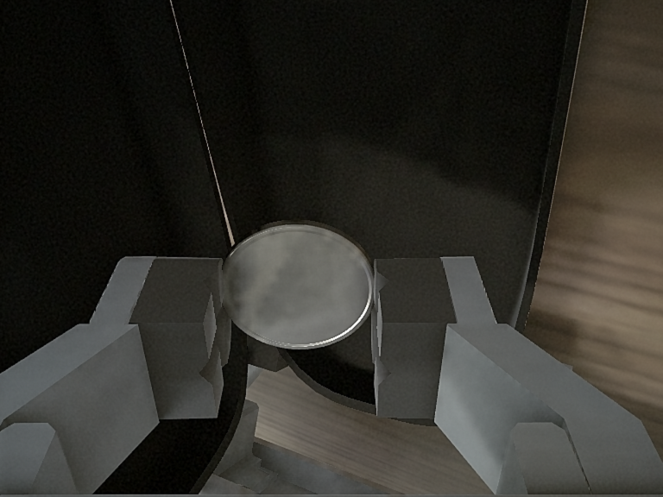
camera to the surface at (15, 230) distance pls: Seen from the camera, the surface at (15, 230) lies at a depth of 100 mm.
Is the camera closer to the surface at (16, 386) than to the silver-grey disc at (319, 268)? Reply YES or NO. YES.
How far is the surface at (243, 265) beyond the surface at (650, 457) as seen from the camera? Taking the surface at (650, 457) as the reference, the surface at (243, 265) is farther away by 32 mm.
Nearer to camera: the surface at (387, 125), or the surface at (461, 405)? Looking at the surface at (387, 125) and the surface at (461, 405), what sits nearer the lens is the surface at (461, 405).
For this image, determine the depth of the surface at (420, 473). By my estimate, the surface at (420, 473) is 215 mm from the camera.
